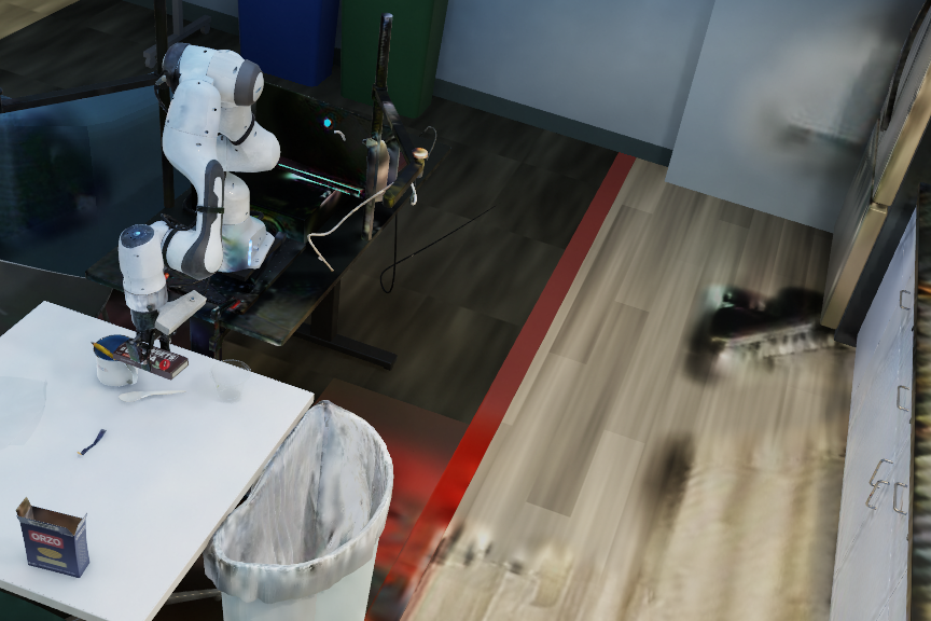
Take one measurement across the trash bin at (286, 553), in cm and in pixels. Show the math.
Actual size ≈ 31.4 cm
Edges: (243, 503), (381, 533)
Apparent size = sqrt((381 - 243)^2 + (533 - 503)^2) = 141 px
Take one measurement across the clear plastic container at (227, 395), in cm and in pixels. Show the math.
Actual size ≈ 10.1 cm
Edges: (219, 398), (235, 360)
Apparent size = sqrt((235 - 219)^2 + (398 - 360)^2) = 41 px
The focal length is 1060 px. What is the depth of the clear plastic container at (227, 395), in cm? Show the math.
Depth = focal length * actual size / apparent size = 1060 * 10.1 / 41 = 261.1 cm
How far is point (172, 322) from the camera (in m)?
2.310
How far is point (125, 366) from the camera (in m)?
2.527
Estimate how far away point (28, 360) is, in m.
2.571
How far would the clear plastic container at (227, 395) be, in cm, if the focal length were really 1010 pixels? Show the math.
Depth = focal length * actual size / apparent size = 1010 * 10.1 / 41 = 248.8 cm
